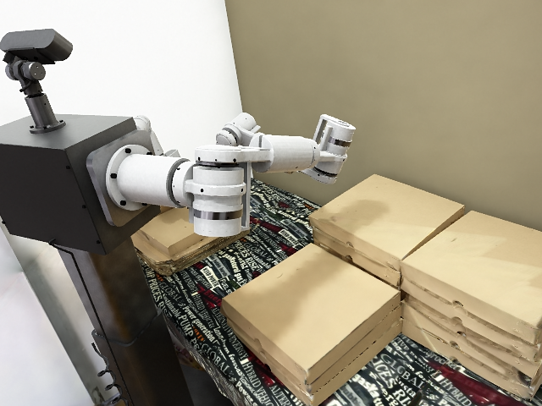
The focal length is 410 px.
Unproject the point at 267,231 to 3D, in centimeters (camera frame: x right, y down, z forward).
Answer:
(-1.4, 11.0, 158.1)

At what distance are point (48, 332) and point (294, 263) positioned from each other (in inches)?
44.11

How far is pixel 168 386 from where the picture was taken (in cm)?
120.1

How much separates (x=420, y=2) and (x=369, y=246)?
0.65 meters

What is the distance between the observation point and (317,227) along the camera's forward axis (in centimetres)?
120.0

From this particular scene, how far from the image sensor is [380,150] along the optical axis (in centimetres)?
136.1

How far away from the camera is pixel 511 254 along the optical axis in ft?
3.08

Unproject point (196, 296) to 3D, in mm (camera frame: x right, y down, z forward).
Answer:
(-233, 296, 1299)

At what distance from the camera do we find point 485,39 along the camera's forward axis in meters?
0.97

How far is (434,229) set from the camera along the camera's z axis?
106.3 centimetres

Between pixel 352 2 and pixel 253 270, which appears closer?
pixel 352 2

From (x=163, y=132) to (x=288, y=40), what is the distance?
62.4 centimetres

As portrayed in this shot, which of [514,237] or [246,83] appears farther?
[246,83]

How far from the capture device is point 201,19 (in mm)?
1650

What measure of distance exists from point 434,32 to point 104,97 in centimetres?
112.7

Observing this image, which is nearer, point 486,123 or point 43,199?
point 43,199

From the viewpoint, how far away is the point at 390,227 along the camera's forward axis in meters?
1.09

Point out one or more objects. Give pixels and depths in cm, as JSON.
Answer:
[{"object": "brown pizza box", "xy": [307, 339], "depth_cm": 90.3}]
